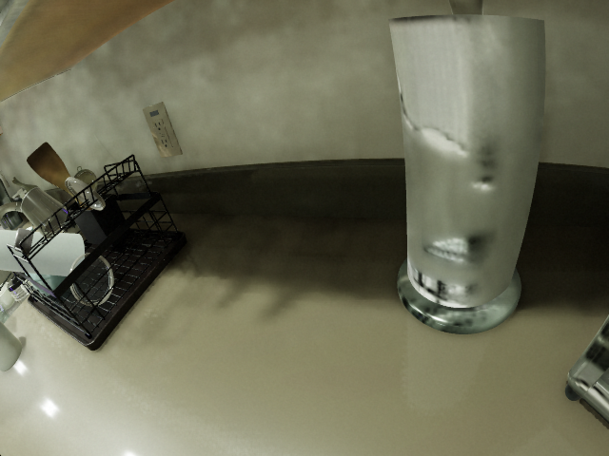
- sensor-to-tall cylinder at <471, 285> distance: 278 millimeters
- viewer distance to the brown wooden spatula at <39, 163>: 539 millimeters
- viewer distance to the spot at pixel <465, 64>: 168 millimeters
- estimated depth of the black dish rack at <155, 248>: 579 millimeters
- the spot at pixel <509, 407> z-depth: 216 millimeters
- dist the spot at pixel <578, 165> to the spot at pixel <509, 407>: 362 millimeters
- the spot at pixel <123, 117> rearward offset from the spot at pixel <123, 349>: 222 millimeters
